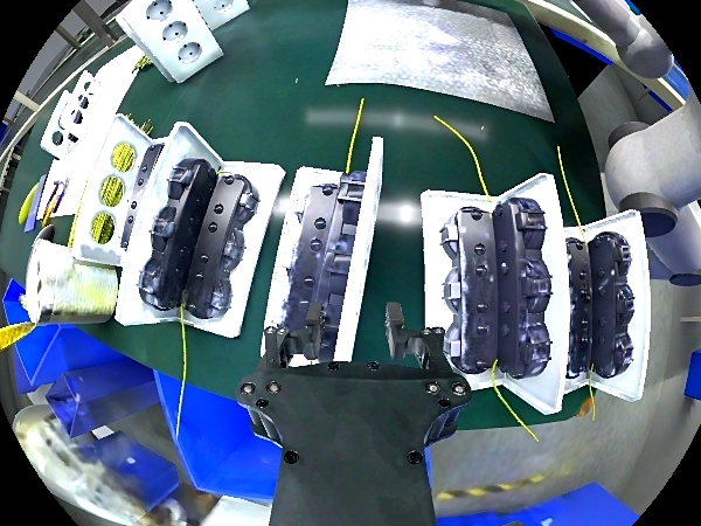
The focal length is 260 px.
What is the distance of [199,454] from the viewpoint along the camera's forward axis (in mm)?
402

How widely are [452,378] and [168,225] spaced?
0.738 ft

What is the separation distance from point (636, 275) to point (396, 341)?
244mm

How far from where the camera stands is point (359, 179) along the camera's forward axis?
0.174 m

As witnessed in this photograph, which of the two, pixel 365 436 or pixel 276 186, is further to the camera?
pixel 276 186

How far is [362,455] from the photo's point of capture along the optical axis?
0.209 feet

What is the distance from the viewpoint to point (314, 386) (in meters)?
0.090

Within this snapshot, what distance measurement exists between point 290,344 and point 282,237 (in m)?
0.131

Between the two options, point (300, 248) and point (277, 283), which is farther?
point (277, 283)

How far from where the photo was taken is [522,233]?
0.165 meters

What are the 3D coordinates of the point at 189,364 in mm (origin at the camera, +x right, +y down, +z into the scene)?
(-176, 110, 235)

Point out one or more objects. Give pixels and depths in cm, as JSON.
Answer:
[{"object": "socket assembly", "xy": [125, 133], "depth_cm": 22.4}, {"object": "grey sheet", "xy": [366, 52], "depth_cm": 26.8}, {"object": "round holder", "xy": [61, 276], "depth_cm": 16.3}]

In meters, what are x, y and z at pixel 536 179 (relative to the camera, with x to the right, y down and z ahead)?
(0.143, -0.065, 0.159)

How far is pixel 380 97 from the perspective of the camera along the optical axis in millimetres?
257

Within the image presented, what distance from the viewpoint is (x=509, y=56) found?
0.255 meters

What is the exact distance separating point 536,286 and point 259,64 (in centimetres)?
41.6

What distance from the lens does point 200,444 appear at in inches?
16.52
